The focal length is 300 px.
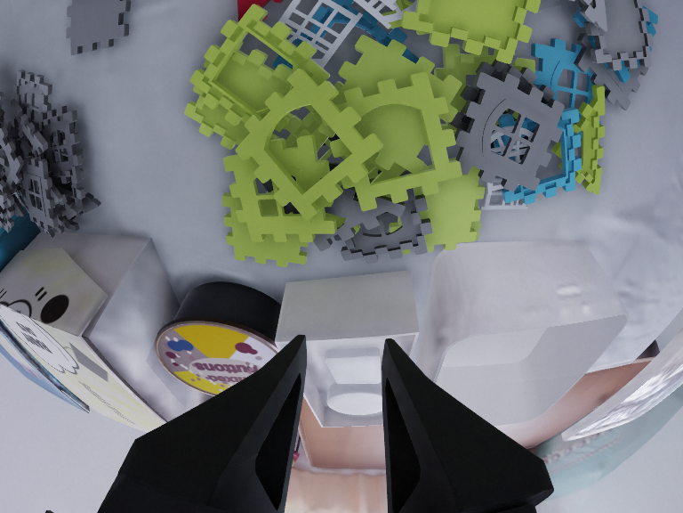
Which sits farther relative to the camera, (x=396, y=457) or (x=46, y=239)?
(x=46, y=239)

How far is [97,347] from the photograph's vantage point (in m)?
0.126

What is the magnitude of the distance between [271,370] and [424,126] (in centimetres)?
11.0

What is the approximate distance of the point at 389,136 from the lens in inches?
4.74

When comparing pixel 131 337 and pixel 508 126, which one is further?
pixel 131 337

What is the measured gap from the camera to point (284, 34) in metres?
0.098

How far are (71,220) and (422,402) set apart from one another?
0.268 m

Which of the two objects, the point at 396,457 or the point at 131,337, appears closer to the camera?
the point at 396,457

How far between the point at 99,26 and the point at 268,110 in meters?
0.121

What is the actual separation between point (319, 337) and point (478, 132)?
141 millimetres

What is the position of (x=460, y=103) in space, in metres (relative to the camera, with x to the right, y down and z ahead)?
(0.058, -0.074, 0.123)

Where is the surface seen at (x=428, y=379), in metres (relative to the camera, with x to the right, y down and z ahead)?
(0.023, 0.033, 0.072)

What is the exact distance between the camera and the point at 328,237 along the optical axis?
0.499ft

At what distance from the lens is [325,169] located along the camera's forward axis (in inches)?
5.04

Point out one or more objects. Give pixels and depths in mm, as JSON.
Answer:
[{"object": "green frame tile", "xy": [293, 100], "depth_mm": 110}, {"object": "translucent plastic box", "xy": [518, 306], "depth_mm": 146}, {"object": "grey window tile", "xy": [503, 94], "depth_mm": 104}, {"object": "grey solid tile", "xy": [111, 12], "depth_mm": 85}]

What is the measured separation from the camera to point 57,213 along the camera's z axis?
5.82 inches

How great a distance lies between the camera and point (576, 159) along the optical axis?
122 millimetres

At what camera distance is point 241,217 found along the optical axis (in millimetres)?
151
